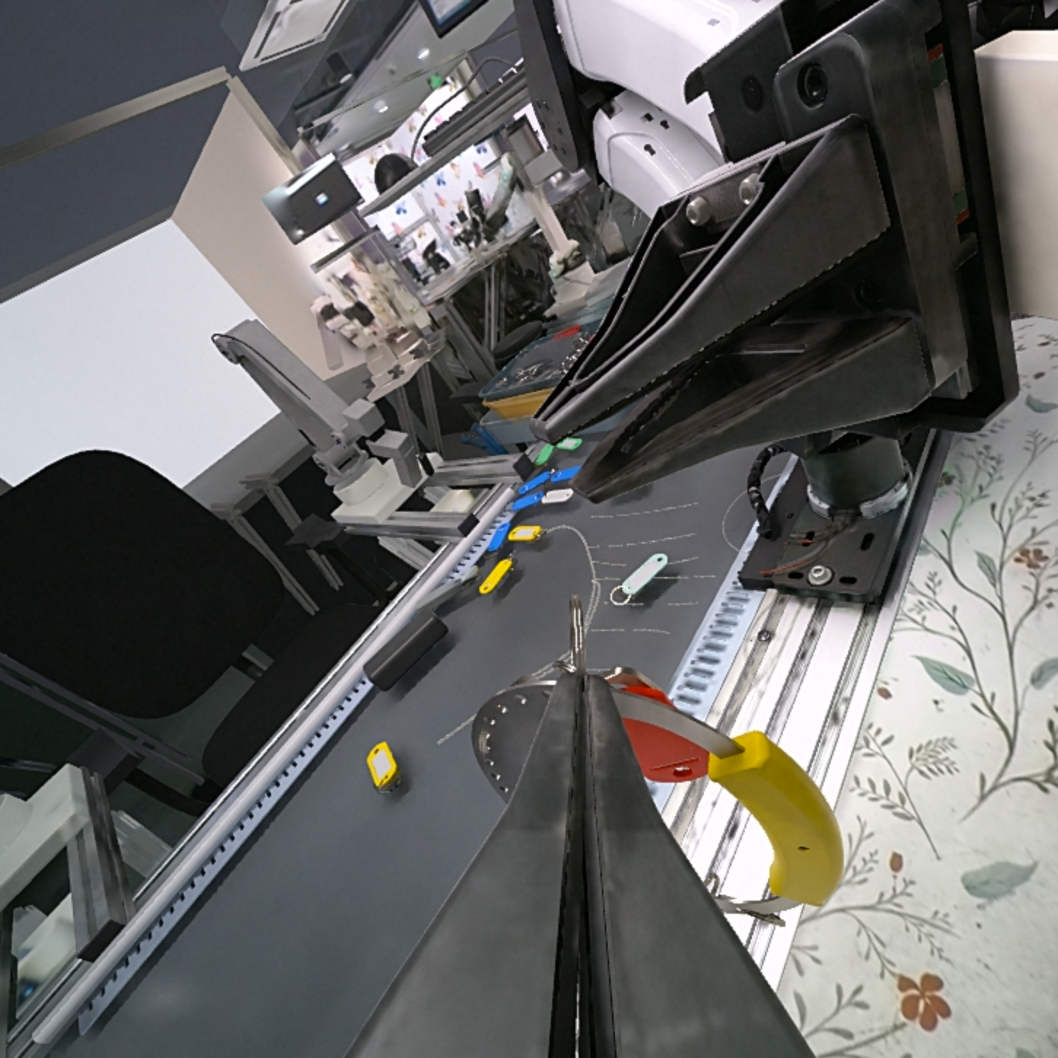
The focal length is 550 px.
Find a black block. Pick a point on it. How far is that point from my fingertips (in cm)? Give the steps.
Where the fingertips would meet: at (582, 704), depth ≈ 10.4 cm
Black block: at (407, 639), depth ≈ 55.9 cm
Forward = object depth − fingertip depth = 55.9 − 10.4 = 45.5 cm
Right of the fingertips ≈ -18.9 cm
Down from the fingertips ≈ 6.8 cm
Distance = √(forward² + right² + down²) = √(45.5² + (-18.9)² + 6.8²) = 49.7 cm
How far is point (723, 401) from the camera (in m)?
0.124
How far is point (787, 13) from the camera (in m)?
0.103
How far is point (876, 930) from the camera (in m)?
0.239
